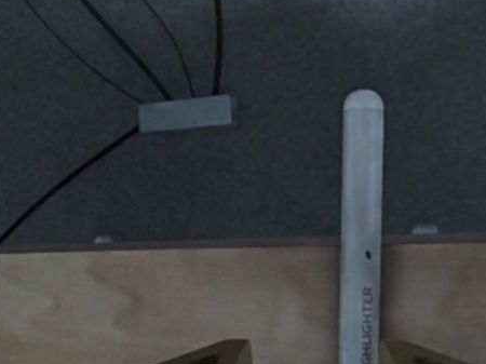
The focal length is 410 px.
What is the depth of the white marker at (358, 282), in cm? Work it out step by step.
Real size ≈ 1.2 cm
Edges: (340, 282), (380, 283)
Size in the image = √((380 − 340)² + (283 − 282)²) = 40 px
Depth = focal length × real size ÷ size in the image = 410 × 1.2 ÷ 40 = 12.3 cm
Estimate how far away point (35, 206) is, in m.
0.879
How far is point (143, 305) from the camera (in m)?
0.156
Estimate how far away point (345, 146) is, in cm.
12.5
